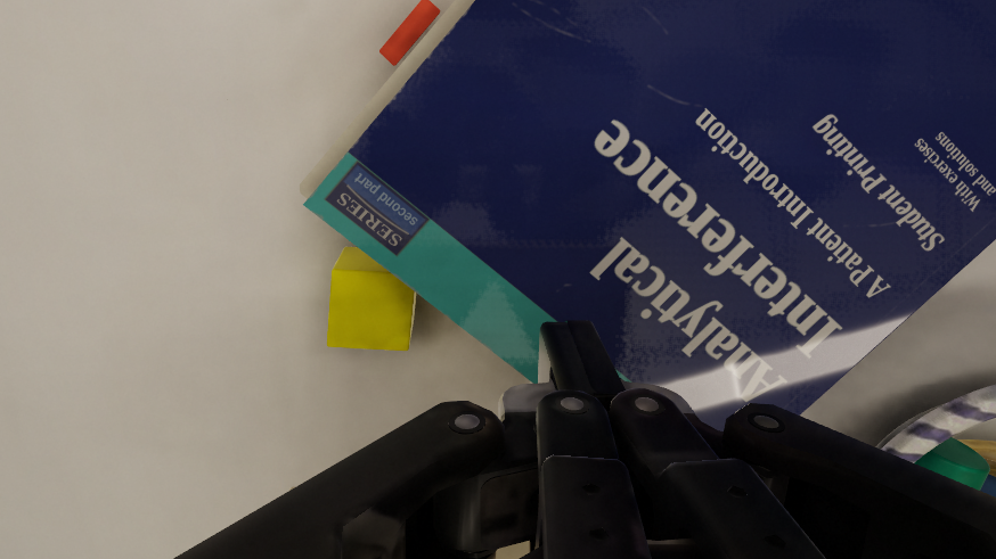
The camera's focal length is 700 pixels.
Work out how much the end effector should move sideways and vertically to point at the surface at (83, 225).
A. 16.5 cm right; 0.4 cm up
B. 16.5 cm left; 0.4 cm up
B.
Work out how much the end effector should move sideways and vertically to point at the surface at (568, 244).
1.2 cm right; 0.9 cm up
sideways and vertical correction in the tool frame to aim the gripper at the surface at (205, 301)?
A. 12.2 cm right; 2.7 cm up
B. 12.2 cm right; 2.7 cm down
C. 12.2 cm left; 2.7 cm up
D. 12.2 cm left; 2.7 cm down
D.
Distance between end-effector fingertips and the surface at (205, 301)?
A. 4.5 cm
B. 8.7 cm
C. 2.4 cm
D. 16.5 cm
D.
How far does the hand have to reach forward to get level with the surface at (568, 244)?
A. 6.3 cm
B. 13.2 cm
A.
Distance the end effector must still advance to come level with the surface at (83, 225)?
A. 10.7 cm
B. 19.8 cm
A.
